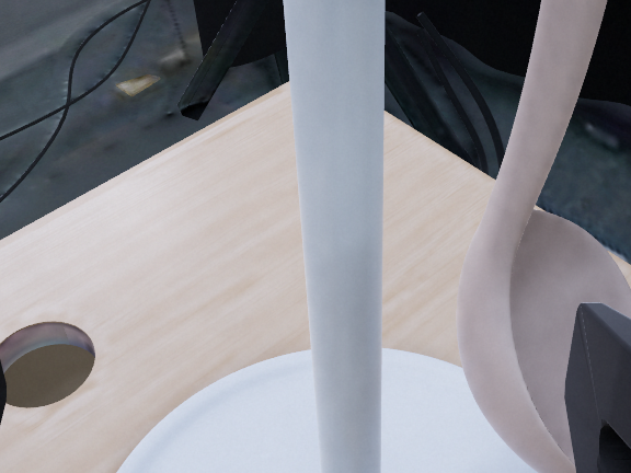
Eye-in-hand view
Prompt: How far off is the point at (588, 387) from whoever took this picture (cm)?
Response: The range from the camera to the point at (588, 387) is 10.0 centimeters.

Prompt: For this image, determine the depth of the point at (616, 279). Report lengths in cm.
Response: Measured from the camera, the point at (616, 279) is 28.0 centimeters away.

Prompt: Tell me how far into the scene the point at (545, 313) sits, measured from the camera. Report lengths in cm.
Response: The depth of the point at (545, 313) is 28.0 centimeters.

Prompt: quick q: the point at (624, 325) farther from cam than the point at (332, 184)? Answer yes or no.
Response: No

